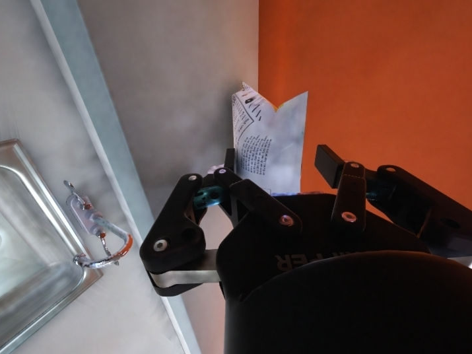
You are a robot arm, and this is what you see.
(1) Estimate the camera's range to the faucet spout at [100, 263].
Solution: 0.368 m
(2) Up or down, going by the wrist camera, to point the end effector at the faucet spout?
Solution: down
(3) Compute the lateral displacement of the faucet spout from the center of the fingertips.
Solution: 0.319 m to the left
